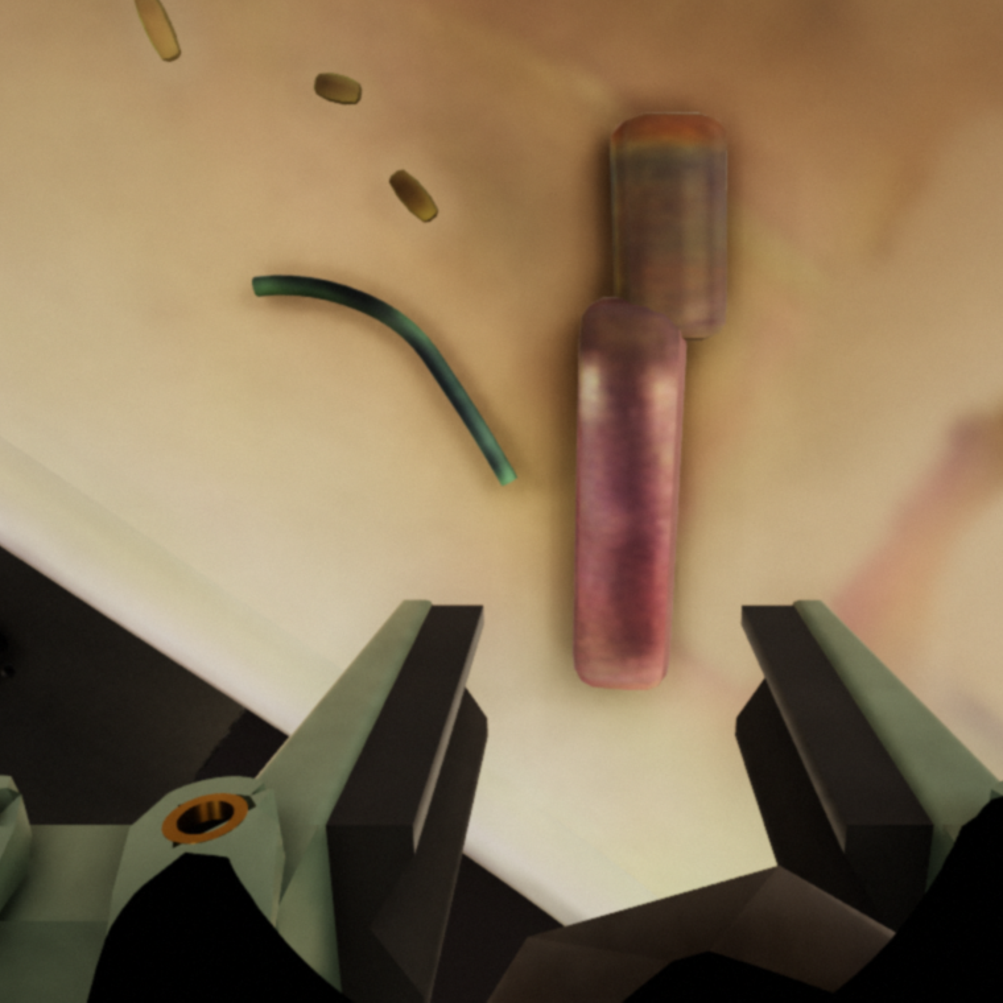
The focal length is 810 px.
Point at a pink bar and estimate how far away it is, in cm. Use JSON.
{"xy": [609, 640], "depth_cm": 14.8}
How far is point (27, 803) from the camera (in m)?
0.696
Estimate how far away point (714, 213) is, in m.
0.130
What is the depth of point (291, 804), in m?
0.071
